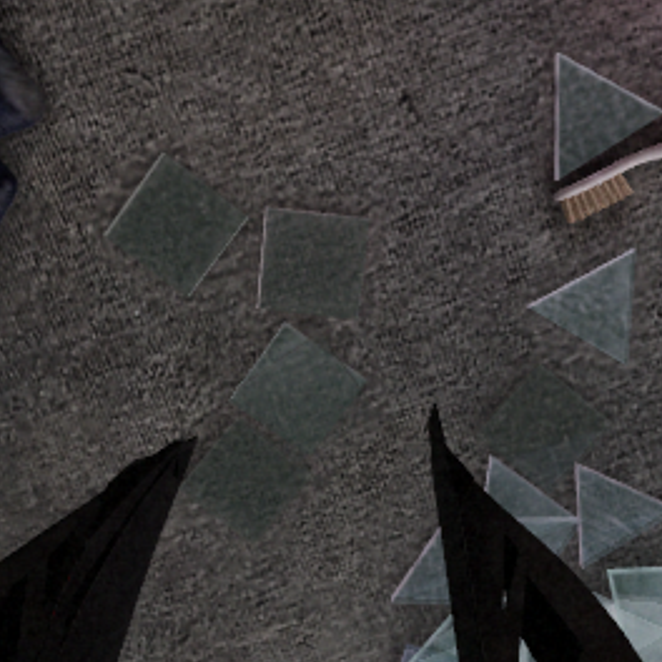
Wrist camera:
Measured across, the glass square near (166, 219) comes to 5.0 centimeters.
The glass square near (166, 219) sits 29.3 centimeters from the camera.
